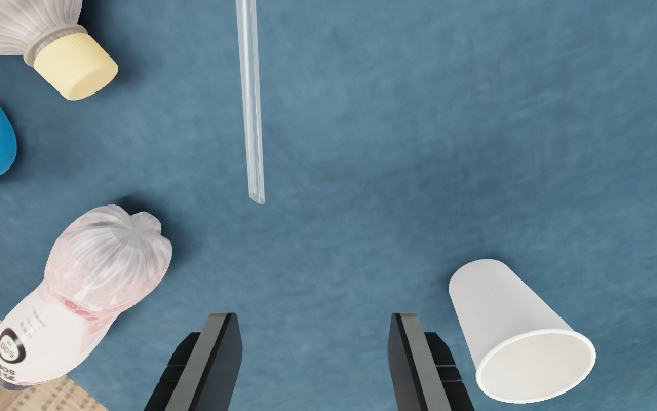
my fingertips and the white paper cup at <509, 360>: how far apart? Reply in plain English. Distance from the fingertips to the white paper cup: 220 mm.
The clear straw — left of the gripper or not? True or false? true
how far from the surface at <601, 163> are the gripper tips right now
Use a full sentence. The straight-line distance between the gripper tips and the surface at <601, 163> is 247 mm.
